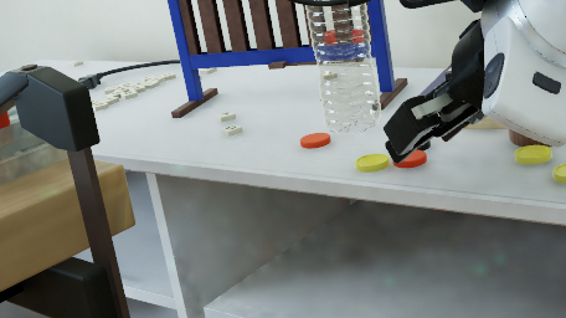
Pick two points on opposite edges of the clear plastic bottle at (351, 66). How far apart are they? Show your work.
Actual span ~ 5.6 cm
Endpoints: (319, 71), (372, 63)
Apparent span = sqrt((372 - 319)**2 + (71 - 63)**2) = 54 px
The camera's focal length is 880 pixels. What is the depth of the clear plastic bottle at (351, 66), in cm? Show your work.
Distance from the camera = focal length * actual span / apparent span = 880 * 5.6 / 54 = 91.3 cm
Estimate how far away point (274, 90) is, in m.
1.156
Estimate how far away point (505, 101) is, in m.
0.584
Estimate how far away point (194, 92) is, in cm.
112.0
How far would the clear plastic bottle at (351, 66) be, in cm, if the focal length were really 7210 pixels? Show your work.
Distance from the camera = focal length * actual span / apparent span = 7210 * 5.6 / 54 = 747.7 cm
